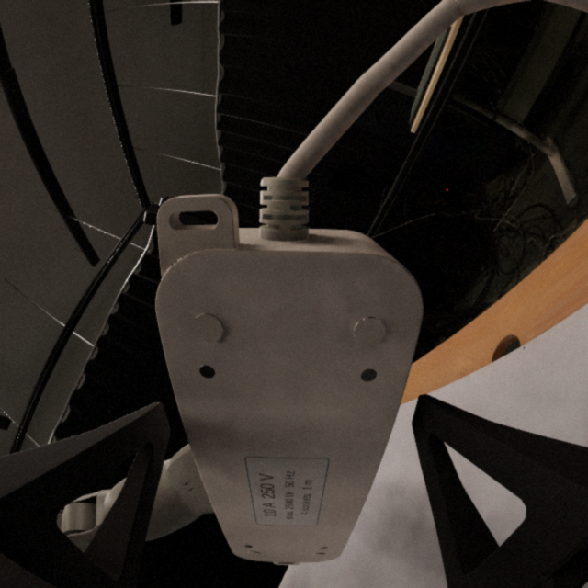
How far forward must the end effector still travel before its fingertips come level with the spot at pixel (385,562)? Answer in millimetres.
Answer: Still 53 millimetres.
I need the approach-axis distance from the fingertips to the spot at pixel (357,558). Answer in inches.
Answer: The spot at pixel (357,558): 4 inches.
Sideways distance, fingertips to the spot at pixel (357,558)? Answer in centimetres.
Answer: 9 centimetres right, approximately.
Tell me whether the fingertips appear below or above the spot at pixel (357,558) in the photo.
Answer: In the photo, the fingertips are above the spot at pixel (357,558).
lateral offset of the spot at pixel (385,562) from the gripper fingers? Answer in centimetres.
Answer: My estimate is 11 centimetres right.
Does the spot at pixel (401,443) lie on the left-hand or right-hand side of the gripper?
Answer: Hmm, right.
